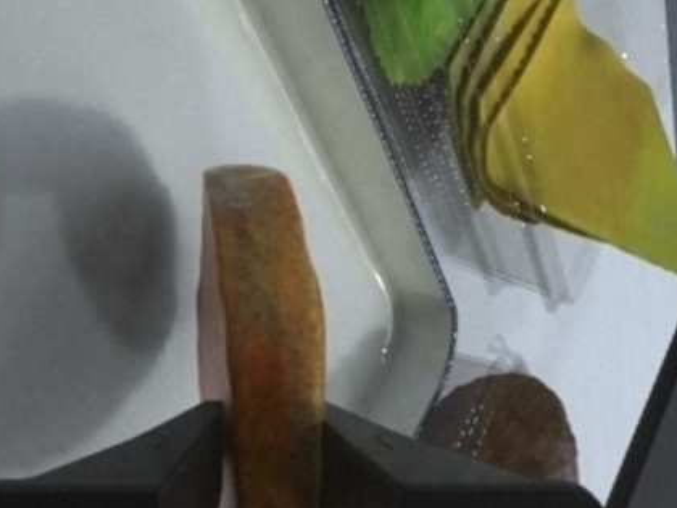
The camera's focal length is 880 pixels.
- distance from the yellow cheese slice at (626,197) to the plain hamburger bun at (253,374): 9.3 in
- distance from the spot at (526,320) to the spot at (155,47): 14.1 in
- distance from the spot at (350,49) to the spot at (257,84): 1.3 in
